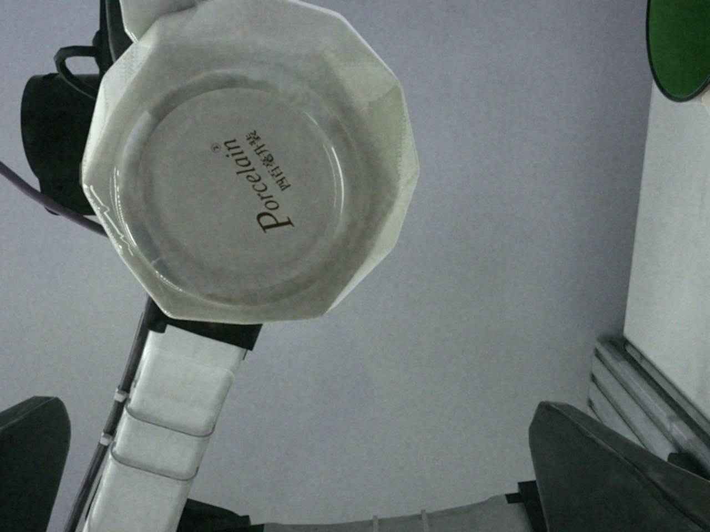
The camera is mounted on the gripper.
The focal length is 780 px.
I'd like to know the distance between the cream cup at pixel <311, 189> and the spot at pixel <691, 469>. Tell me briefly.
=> approx 21.7 inches
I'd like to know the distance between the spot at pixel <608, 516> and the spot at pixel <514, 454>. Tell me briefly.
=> approx 31.4 inches
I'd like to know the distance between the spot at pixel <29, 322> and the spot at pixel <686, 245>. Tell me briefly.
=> approx 25.4 inches
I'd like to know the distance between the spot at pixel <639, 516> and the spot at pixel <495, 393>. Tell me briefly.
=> approx 30.3 inches
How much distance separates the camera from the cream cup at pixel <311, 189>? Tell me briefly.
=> Roughly 6.2 inches.
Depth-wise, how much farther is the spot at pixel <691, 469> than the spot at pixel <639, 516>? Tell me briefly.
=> 19.6 inches farther.
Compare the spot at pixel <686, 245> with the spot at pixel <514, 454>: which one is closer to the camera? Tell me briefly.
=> Should be the spot at pixel <686, 245>.
